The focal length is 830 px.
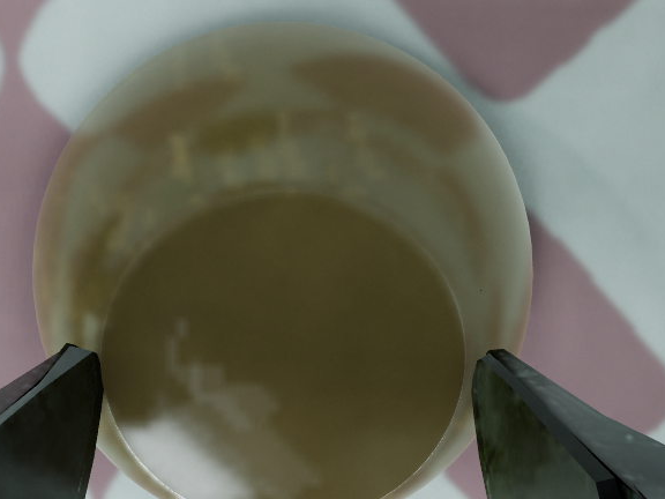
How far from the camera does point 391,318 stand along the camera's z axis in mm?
148

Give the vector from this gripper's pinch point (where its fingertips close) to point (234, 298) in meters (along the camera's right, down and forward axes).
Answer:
(-0.009, -0.008, 0.001)

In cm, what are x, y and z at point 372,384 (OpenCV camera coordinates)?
(0.7, 2.5, 15.1)

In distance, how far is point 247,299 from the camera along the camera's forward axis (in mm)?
145

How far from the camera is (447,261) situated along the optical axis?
14.9 cm

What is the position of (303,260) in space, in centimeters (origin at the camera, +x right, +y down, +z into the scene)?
(-0.5, 0.2, 14.4)

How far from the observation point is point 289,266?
14.4 centimetres

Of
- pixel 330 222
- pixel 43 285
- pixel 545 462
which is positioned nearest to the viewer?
pixel 545 462

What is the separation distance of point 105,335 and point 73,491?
2.7cm

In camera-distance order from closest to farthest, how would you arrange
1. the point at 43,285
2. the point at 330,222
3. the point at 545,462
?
1. the point at 545,462
2. the point at 330,222
3. the point at 43,285

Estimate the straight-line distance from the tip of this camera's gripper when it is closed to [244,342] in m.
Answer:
0.008

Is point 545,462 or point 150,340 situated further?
point 150,340

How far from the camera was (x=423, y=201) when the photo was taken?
149mm

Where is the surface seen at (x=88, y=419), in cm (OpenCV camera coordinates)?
(-4.2, 2.9, 14.1)

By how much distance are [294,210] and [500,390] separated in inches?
1.77

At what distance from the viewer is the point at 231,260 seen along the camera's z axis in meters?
0.14

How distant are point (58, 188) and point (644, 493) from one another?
0.423 feet

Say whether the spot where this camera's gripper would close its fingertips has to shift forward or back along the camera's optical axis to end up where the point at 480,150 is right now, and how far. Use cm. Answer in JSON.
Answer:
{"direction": "forward", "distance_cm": 2.8}

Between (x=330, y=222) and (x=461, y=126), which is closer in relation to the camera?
(x=330, y=222)

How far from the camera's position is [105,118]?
6.67 inches

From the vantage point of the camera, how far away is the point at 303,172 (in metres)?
0.14

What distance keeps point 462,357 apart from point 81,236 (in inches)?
2.91

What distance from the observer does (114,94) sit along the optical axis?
177 mm

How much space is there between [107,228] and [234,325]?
29 mm

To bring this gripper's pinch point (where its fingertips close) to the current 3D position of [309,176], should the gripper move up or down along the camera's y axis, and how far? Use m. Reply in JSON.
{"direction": "up", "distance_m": 0.029}

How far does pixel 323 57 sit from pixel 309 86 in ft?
0.04
